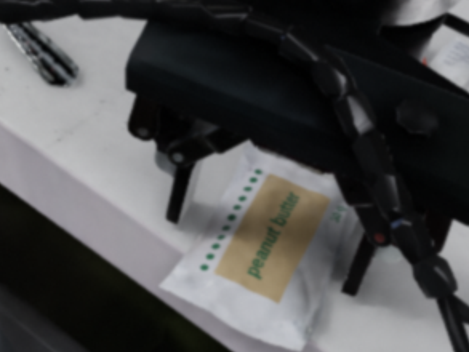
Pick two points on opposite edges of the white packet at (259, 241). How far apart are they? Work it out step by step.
Physical span ≈ 6.1 cm
Edge pixels: (212, 216), (329, 279)
Span in pixels = √((329 - 212)² + (279 - 216)²) = 133 px
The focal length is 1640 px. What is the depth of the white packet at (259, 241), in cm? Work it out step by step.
Distance from the camera = focal length × physical span / span in pixels = 1640 × 6.1 / 133 = 75.2 cm
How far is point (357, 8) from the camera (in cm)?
60.2
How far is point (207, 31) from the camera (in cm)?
58.5
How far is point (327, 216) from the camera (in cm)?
76.4
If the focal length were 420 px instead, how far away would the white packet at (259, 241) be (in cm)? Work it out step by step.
Distance from the camera = focal length × physical span / span in pixels = 420 × 6.1 / 133 = 19.3 cm
